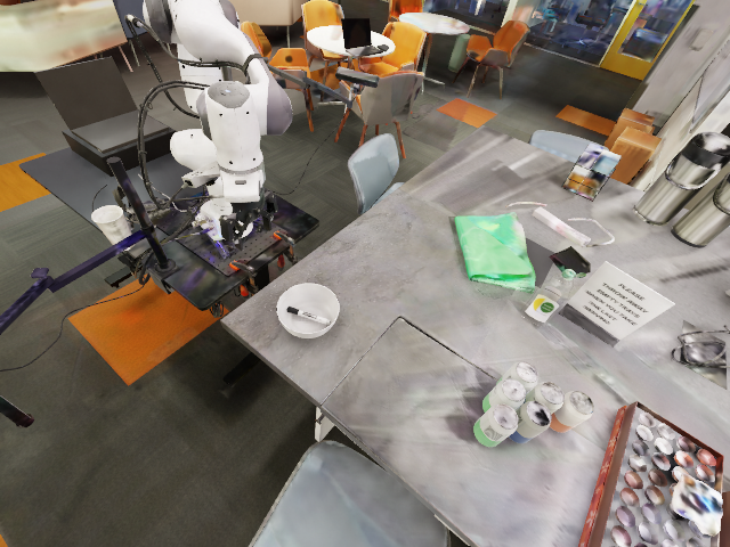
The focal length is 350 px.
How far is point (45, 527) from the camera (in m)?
1.380
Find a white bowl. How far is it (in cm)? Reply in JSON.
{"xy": [318, 300], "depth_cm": 104.0}
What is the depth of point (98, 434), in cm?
161.4
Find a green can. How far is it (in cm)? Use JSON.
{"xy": [525, 375], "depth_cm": 83.4}
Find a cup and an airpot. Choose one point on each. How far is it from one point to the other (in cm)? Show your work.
Cup: pixel (107, 218), depth ~ 120.3 cm
Airpot: pixel (690, 161), depth ~ 134.7 cm
Difference in the image plane ~ 217.1 cm
Depth difference = 134.7 - 120.3 = 14.4 cm
Total distance = sqrt(difference in the image plane**2 + depth difference**2) = sqrt(217.1**2 + 14.4**2) = 217.6 cm
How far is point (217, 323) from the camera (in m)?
2.072
